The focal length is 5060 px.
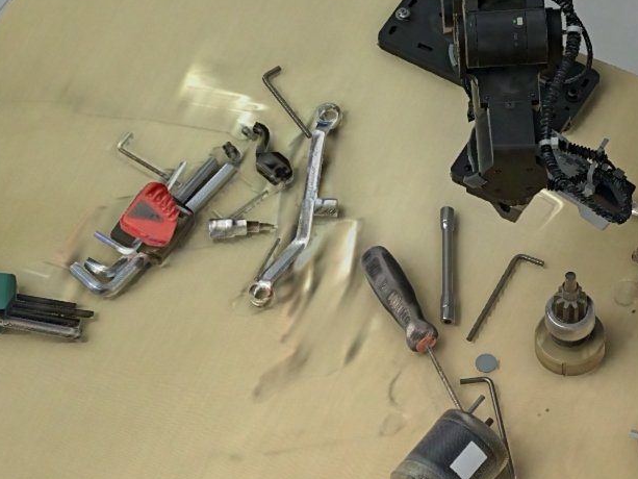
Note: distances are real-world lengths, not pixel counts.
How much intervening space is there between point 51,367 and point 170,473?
153mm

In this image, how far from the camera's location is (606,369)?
4.389m

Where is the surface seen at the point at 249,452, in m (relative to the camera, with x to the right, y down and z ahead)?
(-0.060, 0.183, 4.355)

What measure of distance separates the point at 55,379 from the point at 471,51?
20.31 inches

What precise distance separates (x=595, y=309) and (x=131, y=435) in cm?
42.2

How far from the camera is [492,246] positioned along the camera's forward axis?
4466 mm

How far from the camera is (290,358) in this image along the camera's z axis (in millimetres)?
4407

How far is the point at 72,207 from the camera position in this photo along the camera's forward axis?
450.5 centimetres

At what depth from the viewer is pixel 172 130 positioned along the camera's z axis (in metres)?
4.548

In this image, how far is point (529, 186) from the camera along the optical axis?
4.186 m

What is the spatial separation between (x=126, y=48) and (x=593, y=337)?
534 millimetres

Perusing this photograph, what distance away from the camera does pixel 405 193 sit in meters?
4.501

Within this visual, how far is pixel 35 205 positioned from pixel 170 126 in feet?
0.474

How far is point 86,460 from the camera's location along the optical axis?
14.292 ft

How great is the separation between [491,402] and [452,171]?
0.220 meters

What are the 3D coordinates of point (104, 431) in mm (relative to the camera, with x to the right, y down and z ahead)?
(-185, 166, 4372)

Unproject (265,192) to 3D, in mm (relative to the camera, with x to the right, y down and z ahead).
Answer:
(-47, -42, 4503)

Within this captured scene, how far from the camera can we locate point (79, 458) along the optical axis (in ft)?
14.297
